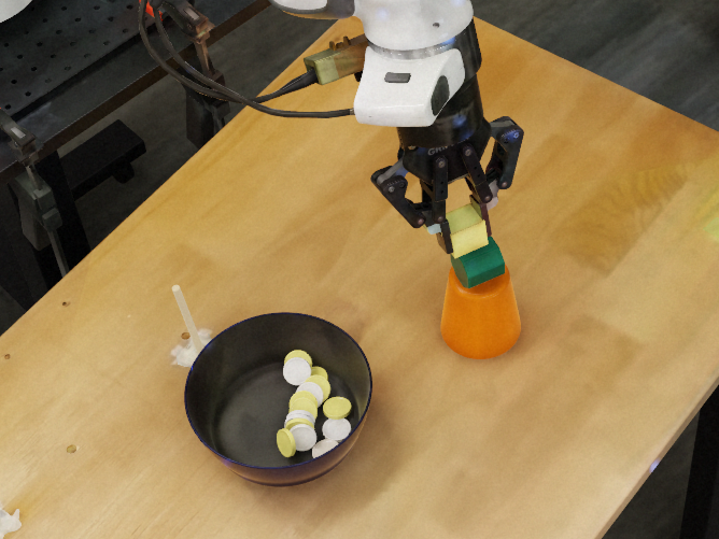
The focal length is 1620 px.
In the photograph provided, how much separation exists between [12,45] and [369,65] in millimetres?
588

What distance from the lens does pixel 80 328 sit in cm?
159.6

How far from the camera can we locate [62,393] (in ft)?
5.086

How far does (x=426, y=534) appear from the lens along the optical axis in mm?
1425

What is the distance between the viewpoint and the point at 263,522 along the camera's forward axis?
144.6 centimetres

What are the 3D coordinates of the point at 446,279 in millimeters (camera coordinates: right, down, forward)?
(86, 10, 1599)

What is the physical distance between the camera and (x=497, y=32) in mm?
1806

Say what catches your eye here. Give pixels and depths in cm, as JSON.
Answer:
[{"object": "orange cup", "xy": [471, 312], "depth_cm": 149.1}, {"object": "yellow block", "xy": [473, 235], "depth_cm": 142.0}, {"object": "black bowl", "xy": [256, 400], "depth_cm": 152.1}]

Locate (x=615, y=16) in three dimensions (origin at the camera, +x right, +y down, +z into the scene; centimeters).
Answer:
(45.5, -45.1, 288.3)

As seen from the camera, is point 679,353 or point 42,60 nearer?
point 679,353

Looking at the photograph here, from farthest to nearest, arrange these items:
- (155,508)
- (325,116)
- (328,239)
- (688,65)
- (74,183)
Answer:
(688,65)
(74,183)
(328,239)
(155,508)
(325,116)

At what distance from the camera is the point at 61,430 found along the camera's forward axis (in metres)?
1.524

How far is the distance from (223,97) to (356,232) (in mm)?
327

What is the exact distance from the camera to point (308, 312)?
62.48 inches

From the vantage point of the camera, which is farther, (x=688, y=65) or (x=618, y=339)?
(x=688, y=65)

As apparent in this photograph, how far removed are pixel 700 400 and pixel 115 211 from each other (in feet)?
4.642

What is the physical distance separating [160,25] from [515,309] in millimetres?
430

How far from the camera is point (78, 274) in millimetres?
1639
